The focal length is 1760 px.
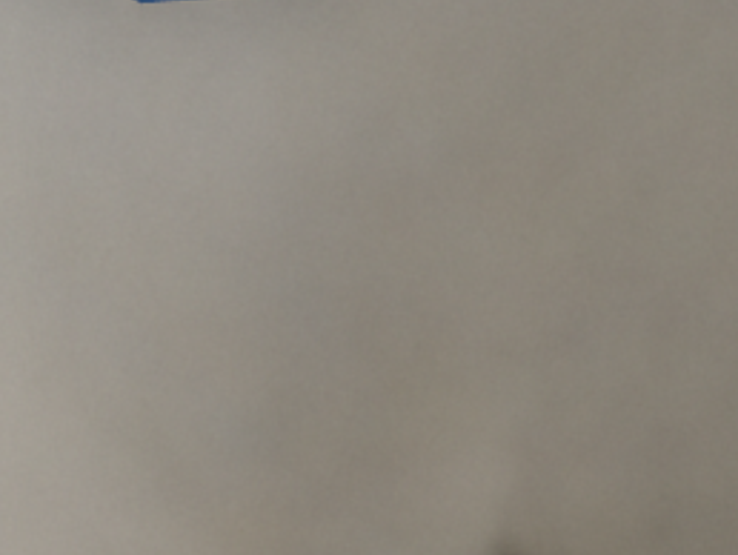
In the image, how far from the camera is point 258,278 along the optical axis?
0.325 feet

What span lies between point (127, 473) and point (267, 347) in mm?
11

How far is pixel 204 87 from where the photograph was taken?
9.7 cm

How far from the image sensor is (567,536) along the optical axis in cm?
10.2

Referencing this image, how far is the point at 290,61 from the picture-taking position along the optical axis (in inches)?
3.79

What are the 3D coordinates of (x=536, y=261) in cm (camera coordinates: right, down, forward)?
(0.9, -0.1, 9.9)

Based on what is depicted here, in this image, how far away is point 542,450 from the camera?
101 mm

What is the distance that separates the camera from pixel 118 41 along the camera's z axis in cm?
9.6

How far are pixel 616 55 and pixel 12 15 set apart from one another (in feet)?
0.108

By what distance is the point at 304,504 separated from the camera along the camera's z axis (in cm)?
10.2

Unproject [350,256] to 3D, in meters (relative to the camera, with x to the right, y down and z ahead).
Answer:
(-0.001, -0.001, 0.099)

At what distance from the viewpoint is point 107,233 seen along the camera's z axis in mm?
99

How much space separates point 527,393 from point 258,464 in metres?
0.016

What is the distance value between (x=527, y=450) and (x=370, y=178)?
1.8 centimetres

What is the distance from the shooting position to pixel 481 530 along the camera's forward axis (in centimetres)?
10.2

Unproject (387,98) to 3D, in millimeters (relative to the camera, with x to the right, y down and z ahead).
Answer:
(1, -10, 97)
